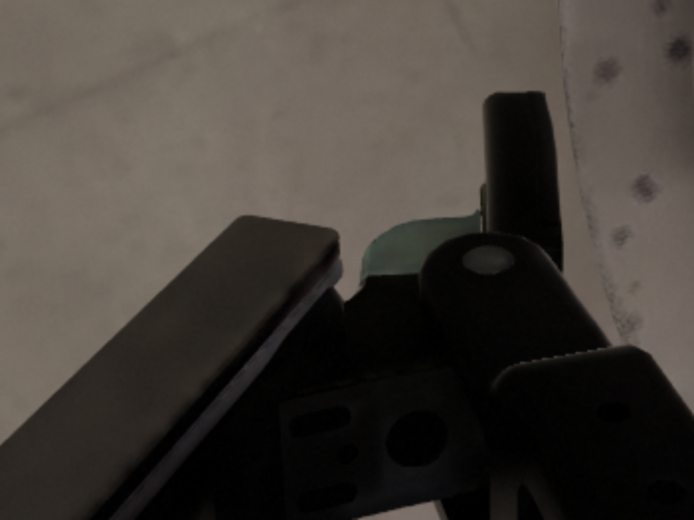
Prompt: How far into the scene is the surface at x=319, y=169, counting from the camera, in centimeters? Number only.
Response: 85.4

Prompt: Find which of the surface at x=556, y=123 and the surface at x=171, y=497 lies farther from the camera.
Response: surface at x=556, y=123

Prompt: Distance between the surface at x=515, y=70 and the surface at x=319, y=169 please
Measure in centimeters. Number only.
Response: 13.1

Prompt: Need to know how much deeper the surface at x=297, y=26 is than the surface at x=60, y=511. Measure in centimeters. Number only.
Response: 71.9

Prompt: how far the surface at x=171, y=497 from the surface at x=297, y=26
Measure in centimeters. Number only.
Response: 72.5

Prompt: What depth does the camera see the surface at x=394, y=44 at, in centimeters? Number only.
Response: 81.1

